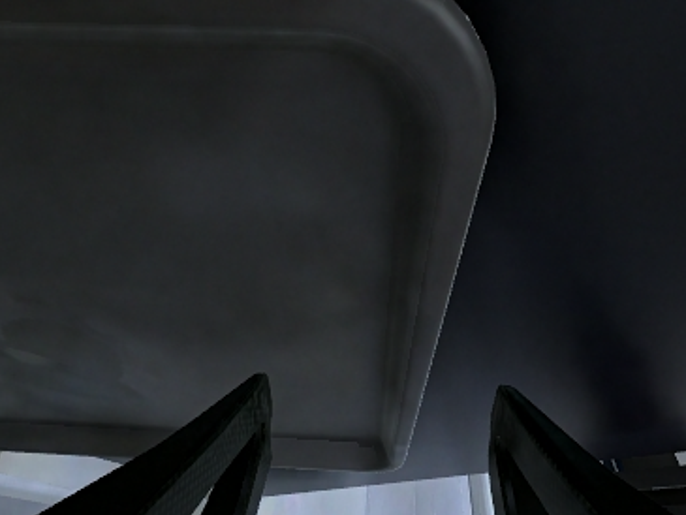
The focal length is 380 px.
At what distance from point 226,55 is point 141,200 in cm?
5.4

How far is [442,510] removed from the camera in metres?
1.131

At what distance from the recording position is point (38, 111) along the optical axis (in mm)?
98

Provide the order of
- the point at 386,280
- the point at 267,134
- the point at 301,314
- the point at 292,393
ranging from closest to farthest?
the point at 267,134
the point at 386,280
the point at 301,314
the point at 292,393

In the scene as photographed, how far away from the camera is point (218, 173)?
10.6 cm

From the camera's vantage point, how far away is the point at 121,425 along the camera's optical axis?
273 millimetres

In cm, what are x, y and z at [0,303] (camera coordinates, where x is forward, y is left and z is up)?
(16.6, 14.0, -1.9)

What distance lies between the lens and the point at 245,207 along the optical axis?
11.3cm

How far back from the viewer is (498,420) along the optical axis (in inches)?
3.36

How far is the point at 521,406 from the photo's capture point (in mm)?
81

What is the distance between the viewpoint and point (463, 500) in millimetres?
1260

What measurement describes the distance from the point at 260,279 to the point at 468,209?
81 millimetres

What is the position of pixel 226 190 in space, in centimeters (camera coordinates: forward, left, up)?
(10.9, 3.2, 1.9)

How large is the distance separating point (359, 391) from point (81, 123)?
0.164m

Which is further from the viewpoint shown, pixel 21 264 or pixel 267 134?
pixel 21 264

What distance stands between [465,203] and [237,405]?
0.066 meters

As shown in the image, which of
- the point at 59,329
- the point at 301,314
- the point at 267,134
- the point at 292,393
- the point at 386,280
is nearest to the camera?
the point at 267,134

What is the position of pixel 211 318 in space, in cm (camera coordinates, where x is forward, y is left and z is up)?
(16.0, 5.3, -2.5)

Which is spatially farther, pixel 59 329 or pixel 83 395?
pixel 83 395

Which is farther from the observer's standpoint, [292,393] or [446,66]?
[292,393]

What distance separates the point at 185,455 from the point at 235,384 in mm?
151

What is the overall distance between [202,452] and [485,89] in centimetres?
7.9

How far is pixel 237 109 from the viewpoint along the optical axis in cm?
9.1
